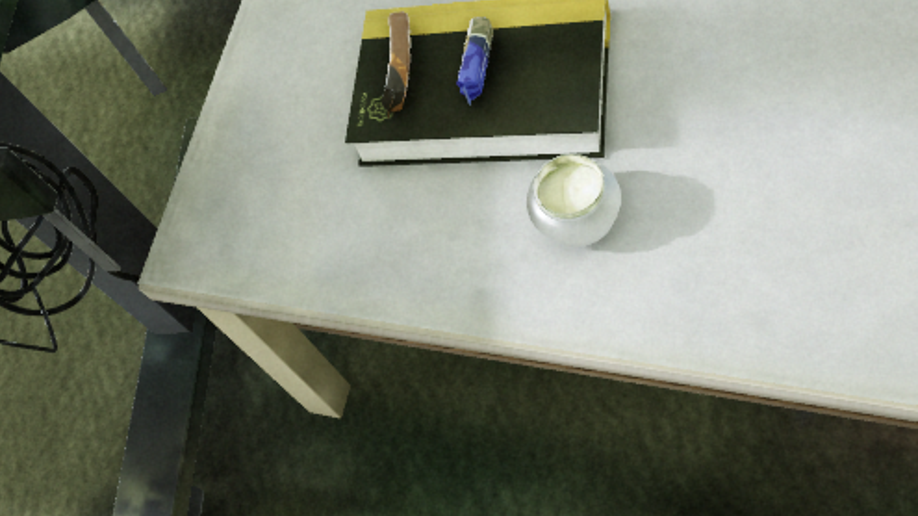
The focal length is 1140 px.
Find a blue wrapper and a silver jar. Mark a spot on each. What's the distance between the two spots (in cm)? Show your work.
Blue wrapper: pixel (481, 26), depth: about 109.0 cm
Silver jar: pixel (573, 182), depth: about 101.4 cm
Gap in the image plane: about 16.7 cm
Depth gap = 109.0 - 101.4 = 7.6 cm
Straight-line distance = sqrt(gap in the image plane^2 + depth gap^2) = sqrt(16.7^2 + 7.6^2) = 18.3 cm
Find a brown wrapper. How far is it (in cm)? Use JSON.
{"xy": [399, 84], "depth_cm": 108.9}
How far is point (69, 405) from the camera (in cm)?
167.4
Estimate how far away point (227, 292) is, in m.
1.14
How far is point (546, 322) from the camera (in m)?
1.01
